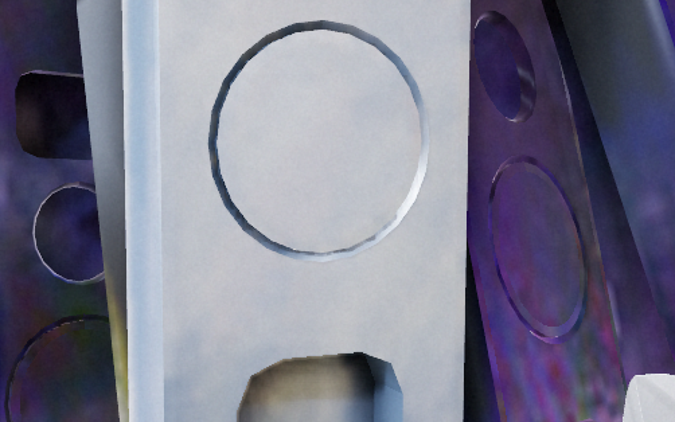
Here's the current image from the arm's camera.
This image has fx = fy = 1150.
Camera-to-spot at (354, 363) range?
Approximately 10.3 cm.
Is the spot at (85, 299) nearer to the point the photo was taken from than the spot at (195, 371)?
no
How far is the spot at (584, 125) away from the spot at (85, 299)?
Approximately 6.0 cm.
Is the spot at (584, 125) more in the foreground than the spot at (211, 195)?
no
Is the spot at (590, 256) or is the spot at (400, 329) the farther one from the camera?
It's the spot at (590, 256).
